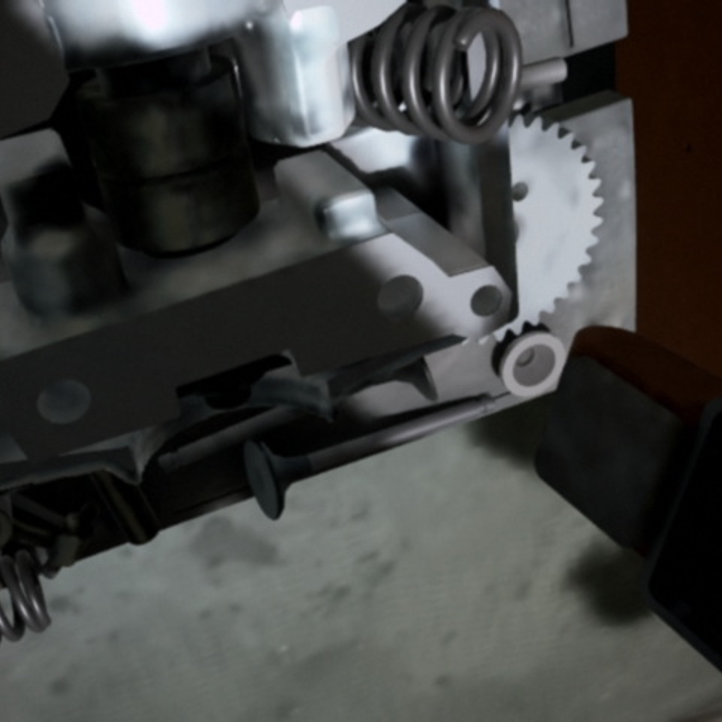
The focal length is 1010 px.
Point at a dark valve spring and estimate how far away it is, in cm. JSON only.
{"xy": [503, 35], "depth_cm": 17.5}
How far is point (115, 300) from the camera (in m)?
0.157
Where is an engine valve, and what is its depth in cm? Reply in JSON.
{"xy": [269, 497], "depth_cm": 28.0}
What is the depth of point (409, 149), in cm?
20.6
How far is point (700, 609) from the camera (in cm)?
14.5
